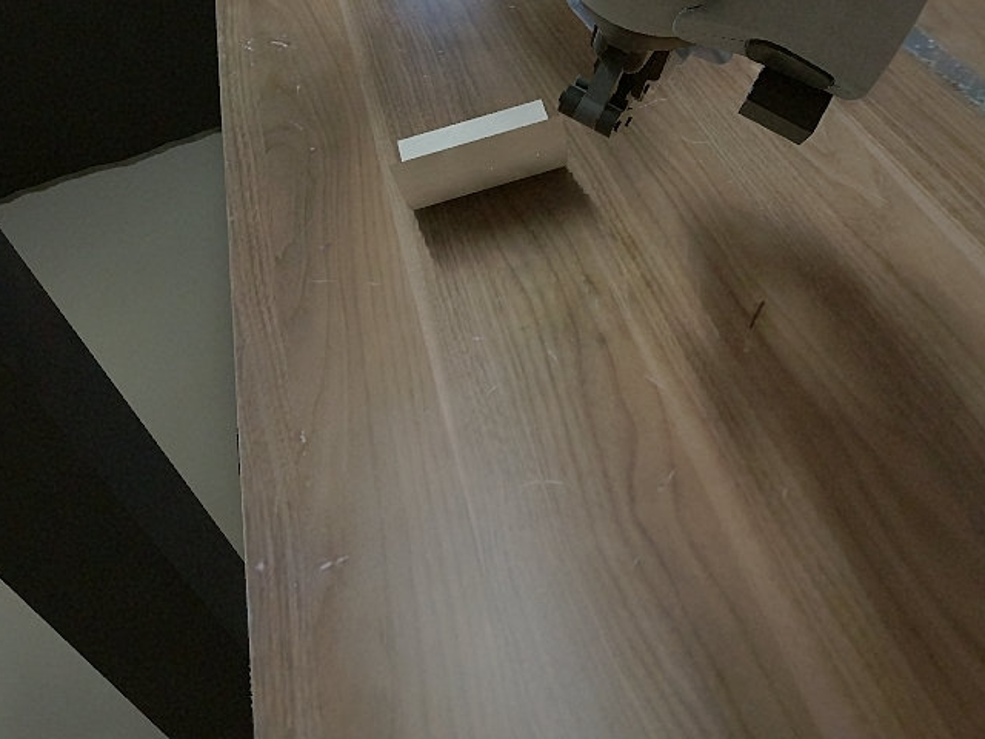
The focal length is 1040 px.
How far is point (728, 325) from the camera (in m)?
0.538
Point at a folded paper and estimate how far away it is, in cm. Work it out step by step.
Position in the image: (513, 147)
Opposite edges: (394, 178), (564, 129)
Span in the image = √((564 - 394)² + (178 - 129)²) = 177 px
Actual span ≈ 10.1 cm
Depth = focal length × actual span / span in the image = 1040 × 10.1 / 177 = 59.3 cm
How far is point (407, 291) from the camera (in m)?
0.607
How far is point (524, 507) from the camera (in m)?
0.482
